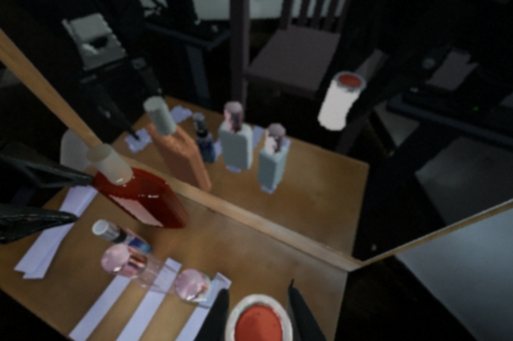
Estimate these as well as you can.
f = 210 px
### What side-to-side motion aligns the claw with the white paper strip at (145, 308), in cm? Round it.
Left by 11 cm

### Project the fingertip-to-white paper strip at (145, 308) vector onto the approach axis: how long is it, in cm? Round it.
8 cm

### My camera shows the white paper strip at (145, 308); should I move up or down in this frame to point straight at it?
Down

